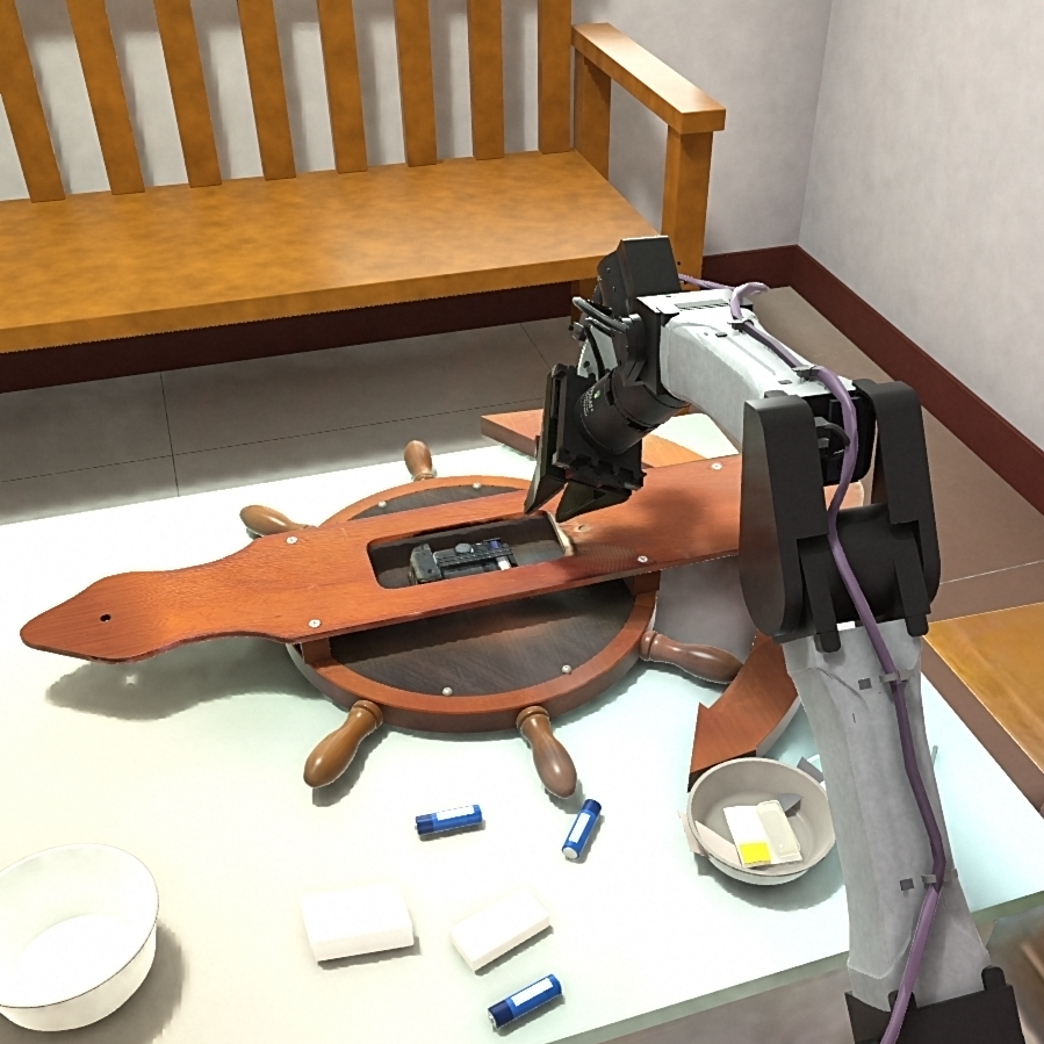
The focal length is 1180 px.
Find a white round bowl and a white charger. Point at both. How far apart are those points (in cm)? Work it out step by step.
White round bowl: at (98, 900), depth ≈ 80.6 cm
White charger: at (373, 926), depth ≈ 78.3 cm
Difference across the image ≈ 19.3 cm
Depth difference = 80.6 - 78.3 = 2.3 cm
Straight-line distance = √(difference across the image² + depth difference²) = √(19.3² + 2.3²) = 19.4 cm
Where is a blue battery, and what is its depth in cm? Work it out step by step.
Location: (518, 1006)
Edge pixels: (488, 1020), (559, 981)
Apparent span = √((559 - 488)² + (1020 - 981)²) = 81 px
True span ≈ 5.1 cm
Distance = focal length × true span / apparent span = 1180 × 5.1 / 81 = 74.3 cm
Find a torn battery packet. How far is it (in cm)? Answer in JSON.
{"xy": [770, 834], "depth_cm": 86.3}
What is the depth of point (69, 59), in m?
2.11
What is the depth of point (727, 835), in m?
0.88
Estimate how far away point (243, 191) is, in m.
2.23
